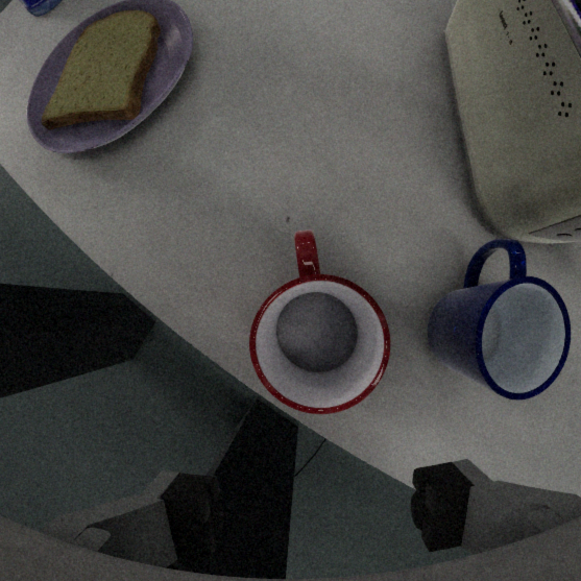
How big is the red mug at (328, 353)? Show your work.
Physical size ~ 7.3 cm
Edges: (273, 292), (367, 396)
Size in pixels = sqrt((367 - 273)**2 + (396 - 292)**2) = 140 px
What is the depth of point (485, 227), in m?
0.280
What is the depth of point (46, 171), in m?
0.276
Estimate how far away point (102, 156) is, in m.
0.277
